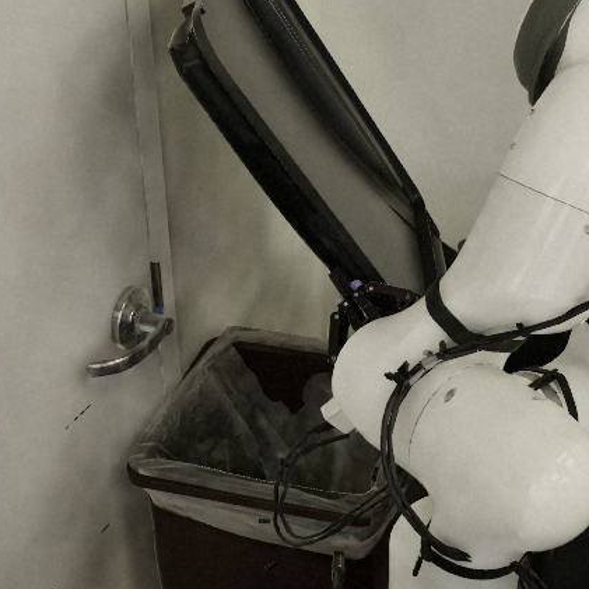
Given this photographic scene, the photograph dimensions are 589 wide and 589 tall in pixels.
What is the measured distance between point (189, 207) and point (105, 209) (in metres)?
0.251

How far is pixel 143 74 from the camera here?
1.508m

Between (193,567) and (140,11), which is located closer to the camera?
(140,11)

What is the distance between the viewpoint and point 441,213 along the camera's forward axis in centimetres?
214.8

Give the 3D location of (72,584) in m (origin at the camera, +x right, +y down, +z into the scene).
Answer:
(-0.307, 0.400, 1.605)

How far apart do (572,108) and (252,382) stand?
3.704ft

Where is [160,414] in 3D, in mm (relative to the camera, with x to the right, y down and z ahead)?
(-198, 178, 1712)

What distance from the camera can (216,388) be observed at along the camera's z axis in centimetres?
180.1

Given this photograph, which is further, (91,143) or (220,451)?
(220,451)

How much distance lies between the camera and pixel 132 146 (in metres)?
1.521

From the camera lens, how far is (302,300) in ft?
7.335

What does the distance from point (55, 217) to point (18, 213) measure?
7.4cm

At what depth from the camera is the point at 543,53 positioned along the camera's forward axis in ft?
2.954

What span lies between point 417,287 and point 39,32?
59.2cm

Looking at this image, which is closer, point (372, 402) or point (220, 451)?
point (372, 402)

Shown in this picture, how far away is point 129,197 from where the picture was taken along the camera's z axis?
154.1 centimetres

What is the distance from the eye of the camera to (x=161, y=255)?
165.1 centimetres
